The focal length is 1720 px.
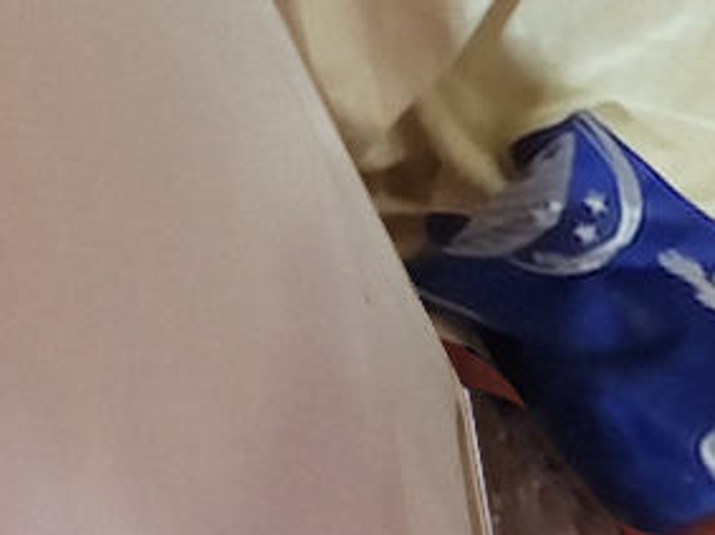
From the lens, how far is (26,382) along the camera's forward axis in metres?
0.41

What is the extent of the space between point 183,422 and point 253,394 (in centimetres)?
9.1

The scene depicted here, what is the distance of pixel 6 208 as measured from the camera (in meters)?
0.43

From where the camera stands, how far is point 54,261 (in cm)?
45.1

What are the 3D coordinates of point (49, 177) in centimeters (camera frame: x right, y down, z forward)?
(-8.3, -2.4, 46.5)

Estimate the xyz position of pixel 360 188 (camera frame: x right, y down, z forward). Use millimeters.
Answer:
(1, -44, 954)

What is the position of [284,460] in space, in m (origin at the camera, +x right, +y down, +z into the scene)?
(-0.027, 0.070, 0.627)

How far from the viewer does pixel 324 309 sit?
0.77 metres

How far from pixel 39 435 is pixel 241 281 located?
0.772ft

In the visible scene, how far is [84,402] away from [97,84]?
127 millimetres

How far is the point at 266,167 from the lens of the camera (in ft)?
2.41

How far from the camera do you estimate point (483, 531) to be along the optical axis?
41.55 inches

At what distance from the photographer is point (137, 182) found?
1.784 ft

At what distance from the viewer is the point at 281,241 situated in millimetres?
724

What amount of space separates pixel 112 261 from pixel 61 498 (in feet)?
0.34

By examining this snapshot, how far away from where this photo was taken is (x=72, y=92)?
1.655 feet
